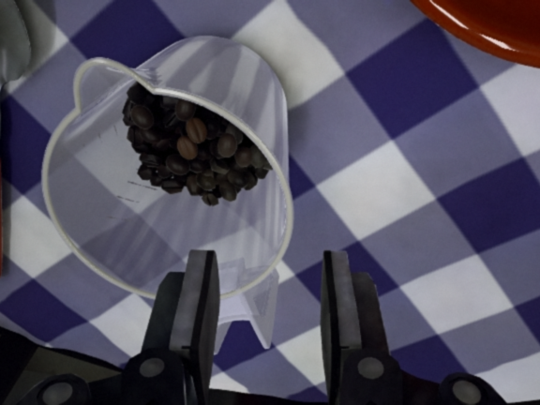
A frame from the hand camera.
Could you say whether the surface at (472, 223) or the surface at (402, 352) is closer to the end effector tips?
The surface at (472, 223).
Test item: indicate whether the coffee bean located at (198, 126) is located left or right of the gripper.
Left.
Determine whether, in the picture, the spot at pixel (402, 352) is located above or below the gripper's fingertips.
Below.
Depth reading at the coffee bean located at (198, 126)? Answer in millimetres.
210 mm.
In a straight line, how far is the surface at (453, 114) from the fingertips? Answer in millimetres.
130 mm.
